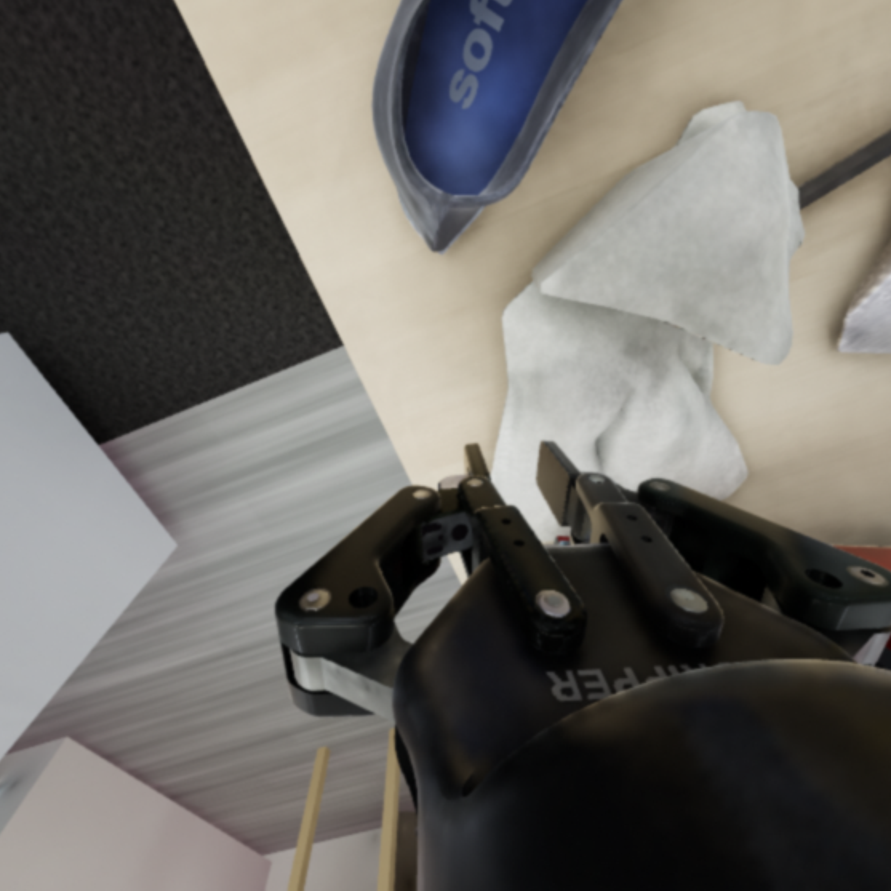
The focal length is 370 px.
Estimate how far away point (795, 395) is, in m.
0.245
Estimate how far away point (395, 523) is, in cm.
10.3
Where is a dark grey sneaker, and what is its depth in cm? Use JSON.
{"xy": [461, 37], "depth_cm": 14.4}
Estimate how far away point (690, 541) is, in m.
0.119
